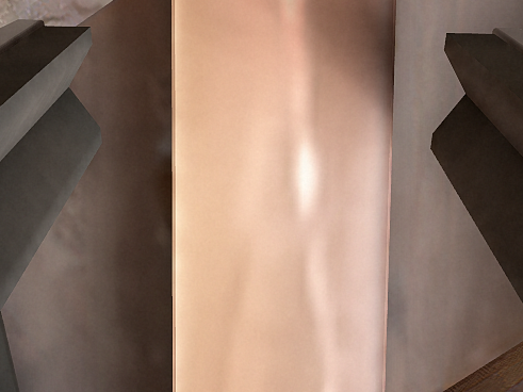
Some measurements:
Find the left/right offset of point <511, 13> relative to the tips of the gripper. (in cm) Just the number. Positive means left.
-5.0
What is the lateral distance, with direction, from the gripper tips to point <164, 215> in cm? Just the number. Count left as positive.
+2.1
From the fingertips, how far forward (along the gripper axis) is point <116, 100> in cm? Just the number.
2.2
Determine if point <116, 100> is positioned left of the end effector. Yes or no?
yes
How far should the end effector advance along its axis to be level with point <511, 13> in cm? Just the number.
2.9
depth of point <164, 215>
(in cm) Just the number.
14.4
